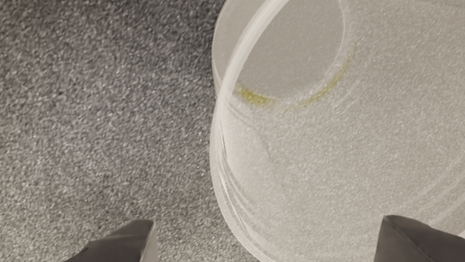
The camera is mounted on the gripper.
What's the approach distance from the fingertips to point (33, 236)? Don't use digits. one hundred ten millimetres
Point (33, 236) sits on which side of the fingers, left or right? left
